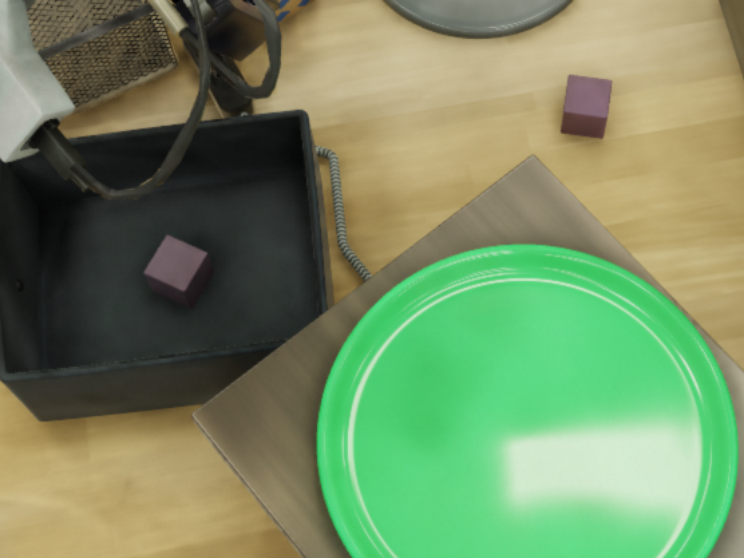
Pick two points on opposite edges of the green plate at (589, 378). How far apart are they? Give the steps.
Physical size ≈ 17.4 cm
Opposite edges: (319, 411), (734, 411)
Size in the image = 734 - 319 = 415 px
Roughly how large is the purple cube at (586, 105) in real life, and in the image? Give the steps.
Physical size ≈ 3.4 cm
Opposite edges: (582, 136), (590, 77)
Size in the image = sqrt((590 - 582)^2 + (136 - 77)^2) = 60 px
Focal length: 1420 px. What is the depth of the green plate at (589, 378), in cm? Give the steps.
Distance from the camera = focal length * physical size / size in the image = 1420 * 17.4 / 415 = 59.5 cm
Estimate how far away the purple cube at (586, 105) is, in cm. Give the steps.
Distance from the camera = focal length * physical size / size in the image = 1420 * 3.4 / 60 = 80.5 cm
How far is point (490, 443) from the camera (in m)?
0.594
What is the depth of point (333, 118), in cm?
82.8
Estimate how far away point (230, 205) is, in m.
0.793
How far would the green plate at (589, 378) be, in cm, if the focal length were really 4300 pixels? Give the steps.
Distance from the camera = focal length * physical size / size in the image = 4300 * 17.4 / 415 = 180.3 cm
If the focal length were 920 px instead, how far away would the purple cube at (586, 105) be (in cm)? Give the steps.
Distance from the camera = focal length * physical size / size in the image = 920 * 3.4 / 60 = 52.1 cm
